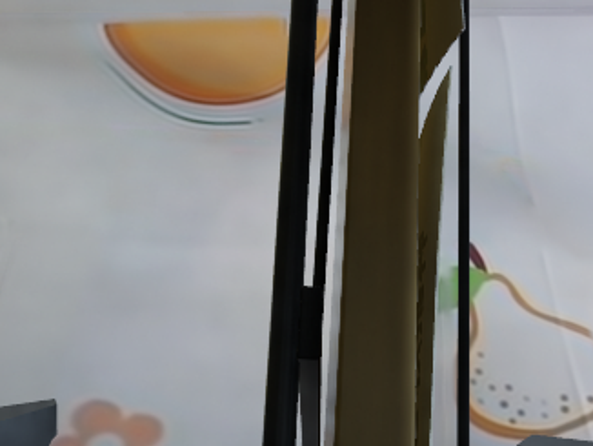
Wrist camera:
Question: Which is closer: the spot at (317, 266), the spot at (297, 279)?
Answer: the spot at (297, 279)

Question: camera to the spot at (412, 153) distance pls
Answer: 130 mm

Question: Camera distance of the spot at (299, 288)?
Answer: 128 mm

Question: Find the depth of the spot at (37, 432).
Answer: 118 mm

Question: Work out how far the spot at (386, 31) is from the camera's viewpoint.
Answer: 138 mm

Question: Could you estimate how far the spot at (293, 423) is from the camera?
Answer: 121 mm

